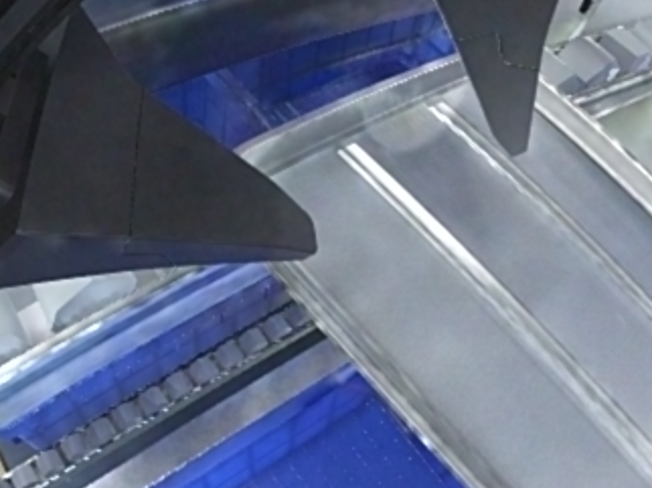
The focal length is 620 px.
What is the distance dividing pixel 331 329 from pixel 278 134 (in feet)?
0.233

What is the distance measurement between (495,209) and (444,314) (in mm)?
49

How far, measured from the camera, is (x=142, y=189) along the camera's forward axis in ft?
0.344

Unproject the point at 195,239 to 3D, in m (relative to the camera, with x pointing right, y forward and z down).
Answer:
(-0.023, 0.109, -0.001)

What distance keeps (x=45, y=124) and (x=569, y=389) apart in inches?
6.03

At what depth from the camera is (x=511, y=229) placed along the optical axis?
202 mm

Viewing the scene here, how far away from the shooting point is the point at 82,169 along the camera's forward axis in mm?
96

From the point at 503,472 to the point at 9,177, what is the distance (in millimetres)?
136

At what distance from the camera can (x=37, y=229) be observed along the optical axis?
8.4cm

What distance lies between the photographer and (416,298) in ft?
0.590

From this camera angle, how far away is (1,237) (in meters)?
0.084

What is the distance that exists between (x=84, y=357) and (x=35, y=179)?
0.108 metres

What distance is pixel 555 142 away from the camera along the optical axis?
0.234 meters

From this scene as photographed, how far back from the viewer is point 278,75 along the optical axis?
0.978 meters

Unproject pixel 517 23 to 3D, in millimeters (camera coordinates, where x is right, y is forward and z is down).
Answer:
(23, 73, -29)

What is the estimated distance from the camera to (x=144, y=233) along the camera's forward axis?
0.100 metres

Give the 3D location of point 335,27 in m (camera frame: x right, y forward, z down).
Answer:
(0.003, 0.284, -0.103)

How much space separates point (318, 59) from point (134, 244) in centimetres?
96.0
